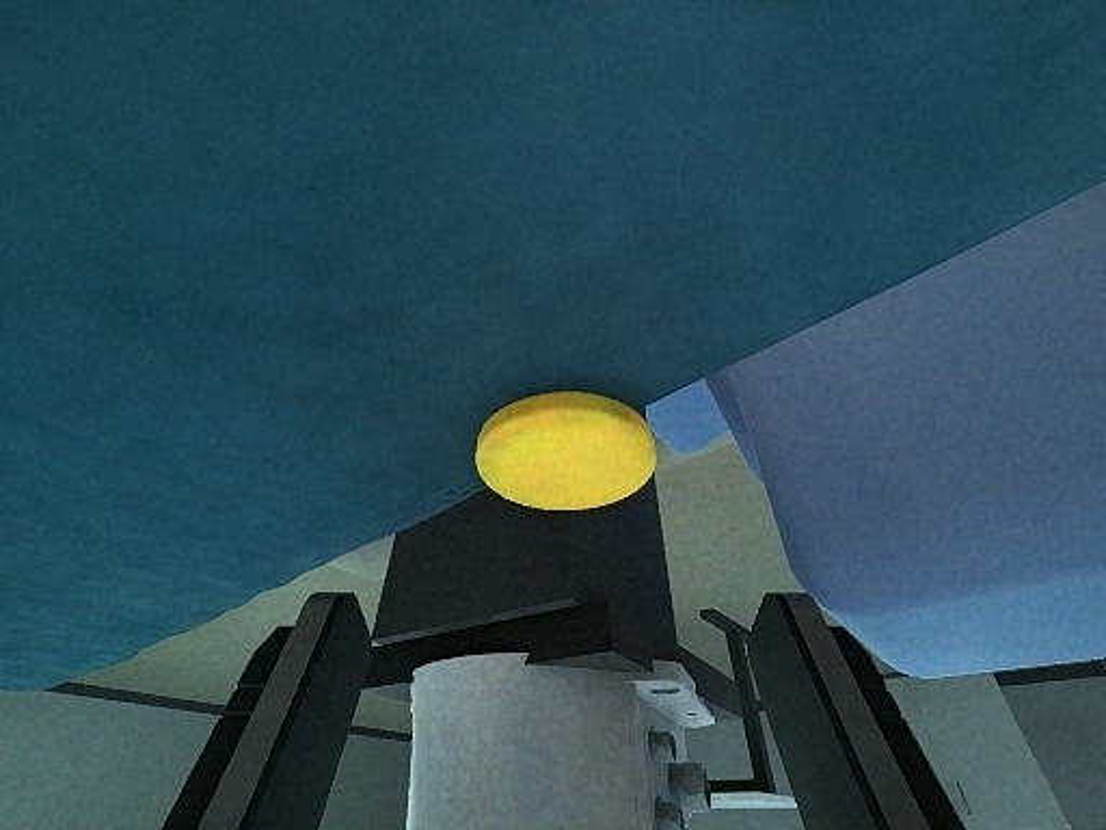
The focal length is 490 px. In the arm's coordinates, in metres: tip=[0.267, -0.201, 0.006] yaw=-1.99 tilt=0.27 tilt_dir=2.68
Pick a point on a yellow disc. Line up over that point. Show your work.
Yellow disc: pixel (567, 472)
Going straight down, the gripper lands at: (560, 444)
Gap right in the picture ≈ 0.002 m
Gap up in the picture ≈ -0.014 m
Picture right, in the arm's axes = (cos(yaw), sin(yaw)) = (cos(-1.99), sin(-1.99)) = (-0.407, -0.913)
Picture up, in the arm's axes = (-sin(yaw), cos(yaw)) = (0.913, -0.407)
Move = gap right × picture right + gap up × picture up = 0.002 × (-0.407, -0.913) + (-0.014) × (0.913, -0.407) = (-0.014, 0.004) m
Goal = tip + move = (0.267, -0.201) + (-0.014, 0.004) = (0.253, -0.197) m
Distance to move = √((-0.014)² + 0.004²) = 0.015 m
Lined up before moving (within 0.02 m)? 0.015 < 0.02, so yes
